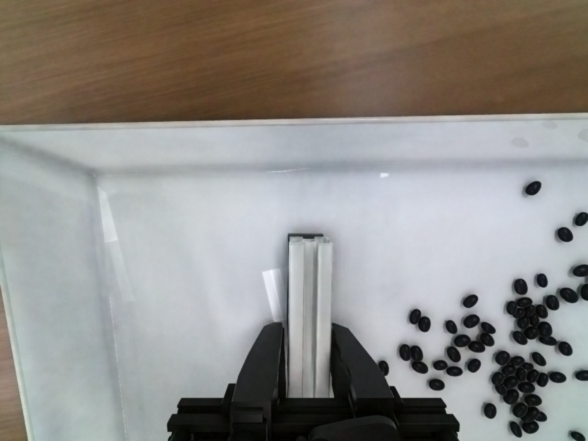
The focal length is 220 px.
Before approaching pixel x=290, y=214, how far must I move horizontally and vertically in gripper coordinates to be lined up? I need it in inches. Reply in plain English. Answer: The alignment correction needed for pixel x=290, y=214 in the tool frame is 0.3 in left and 2.8 in up.
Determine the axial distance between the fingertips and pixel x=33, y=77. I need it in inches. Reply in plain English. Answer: Moving straight along its axis, the tool tip reaches the level of pixel x=33, y=77 after 0.4 in.
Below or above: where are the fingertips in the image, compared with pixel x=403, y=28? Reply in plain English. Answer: The fingertips appear below pixel x=403, y=28 in the image.
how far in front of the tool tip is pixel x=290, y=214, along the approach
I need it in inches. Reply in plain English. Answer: The axial distance from the jaws to pixel x=290, y=214 is 0.3 in.
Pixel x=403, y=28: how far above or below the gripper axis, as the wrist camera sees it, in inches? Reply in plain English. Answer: The vertical component of pixel x=403, y=28's offset from the gripper axis, in the wrist image, is 6.5 in up.
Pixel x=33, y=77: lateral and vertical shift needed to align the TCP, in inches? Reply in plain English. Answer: The in-plane displacement between the gripper axis and pixel x=33, y=77 amounts to 5.6 in left and 5.6 in up.
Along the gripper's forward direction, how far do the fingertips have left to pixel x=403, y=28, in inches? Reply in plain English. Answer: Projected onto the approach axis, the distance from the fingertips to pixel x=403, y=28 comes to 0.4 in.
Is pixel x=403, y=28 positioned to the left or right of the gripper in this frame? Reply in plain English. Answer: Relative to the gripper, pixel x=403, y=28 is on the right.
